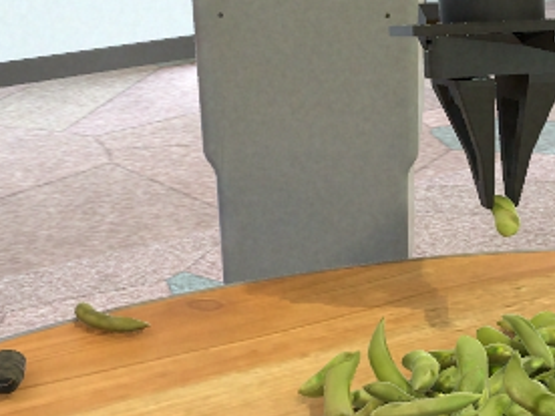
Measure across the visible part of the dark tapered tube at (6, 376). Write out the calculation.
Physical size ≈ 2.4 cm
Edges: (6, 349), (6, 393)
Apparent size = 393 - 349 = 44 px
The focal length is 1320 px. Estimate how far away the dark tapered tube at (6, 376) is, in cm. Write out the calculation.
Depth = focal length · physical size / apparent size = 1320 · 2.4 / 44 = 72.0 cm
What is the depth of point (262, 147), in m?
1.119
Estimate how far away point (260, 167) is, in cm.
112.6
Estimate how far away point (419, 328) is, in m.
0.750
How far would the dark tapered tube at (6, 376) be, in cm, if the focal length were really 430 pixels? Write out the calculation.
Depth = focal length · physical size / apparent size = 430 · 2.4 / 44 = 23.5 cm
